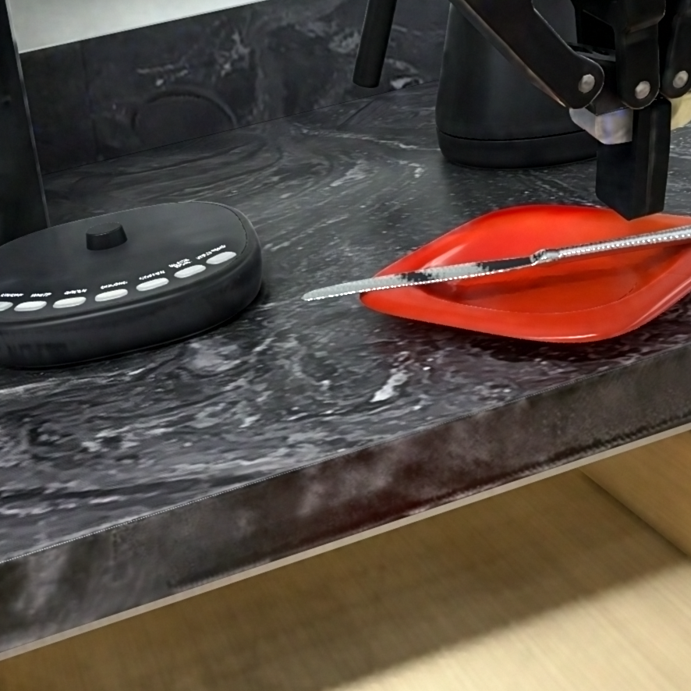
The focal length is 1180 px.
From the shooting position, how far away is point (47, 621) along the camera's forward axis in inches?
17.14

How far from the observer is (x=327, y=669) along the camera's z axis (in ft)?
1.89

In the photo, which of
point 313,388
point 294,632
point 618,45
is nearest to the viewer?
point 618,45

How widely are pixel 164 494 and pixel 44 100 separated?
1.955ft

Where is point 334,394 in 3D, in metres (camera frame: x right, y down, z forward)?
(-0.005, 0.021, 0.507)

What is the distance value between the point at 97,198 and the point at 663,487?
473 mm

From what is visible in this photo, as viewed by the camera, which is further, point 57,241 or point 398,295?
point 57,241

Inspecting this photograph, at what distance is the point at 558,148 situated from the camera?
2.479 feet

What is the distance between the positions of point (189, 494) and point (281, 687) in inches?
6.52

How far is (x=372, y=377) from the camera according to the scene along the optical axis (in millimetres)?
517

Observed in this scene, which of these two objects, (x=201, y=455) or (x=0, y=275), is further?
(x=0, y=275)

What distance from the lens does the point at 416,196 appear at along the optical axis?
0.75 m

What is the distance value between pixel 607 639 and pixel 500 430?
0.495ft

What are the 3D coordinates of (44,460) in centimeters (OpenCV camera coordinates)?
(-12.7, 4.8, 49.1)

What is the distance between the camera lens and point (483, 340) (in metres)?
0.54

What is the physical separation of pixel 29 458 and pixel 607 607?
292 mm

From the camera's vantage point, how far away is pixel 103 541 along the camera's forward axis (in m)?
0.43

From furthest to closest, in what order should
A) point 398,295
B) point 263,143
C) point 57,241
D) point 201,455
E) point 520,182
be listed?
point 263,143 → point 520,182 → point 57,241 → point 398,295 → point 201,455

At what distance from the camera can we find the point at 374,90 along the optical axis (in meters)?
1.05

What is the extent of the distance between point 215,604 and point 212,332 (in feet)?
0.51

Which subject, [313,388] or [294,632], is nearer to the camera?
[313,388]

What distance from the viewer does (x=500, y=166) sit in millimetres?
772

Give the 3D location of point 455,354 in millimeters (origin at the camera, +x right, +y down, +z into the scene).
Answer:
(49, 4, 526)
